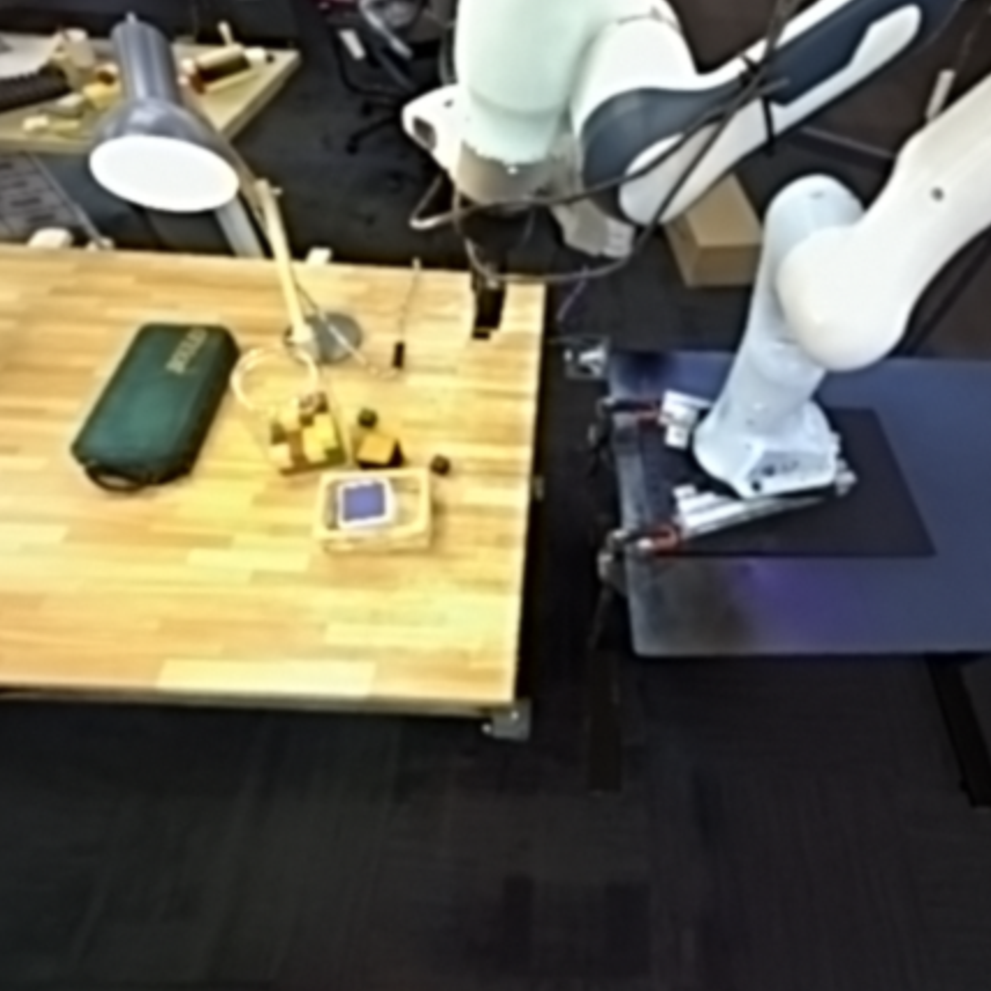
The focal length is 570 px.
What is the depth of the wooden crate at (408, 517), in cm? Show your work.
Physical span ~ 17.1 cm
Edges: (317, 514), (430, 508)
Span in pixels = sqrt((430 - 317)**2 + (514 - 508)**2) = 113 px
Depth = focal length * physical span / span in pixels = 570 * 17.1 / 113 = 86.3 cm
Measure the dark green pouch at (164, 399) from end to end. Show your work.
Physical span ~ 33.5 cm
Edges: (112, 490), (209, 324)
Span in pixels = sqrt((209 - 112)**2 + (490 - 324)**2) = 192 px
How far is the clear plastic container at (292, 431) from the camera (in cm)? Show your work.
Physical span ~ 20.7 cm
Edges: (262, 349), (316, 474)
Span in pixels = sqrt((316 - 262)**2 + (474 - 349)**2) = 136 px
Depth = focal length * physical span / span in pixels = 570 * 20.7 / 136 = 86.8 cm
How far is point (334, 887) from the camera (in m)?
1.23
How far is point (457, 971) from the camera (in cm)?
116.9
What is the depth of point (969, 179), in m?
0.50
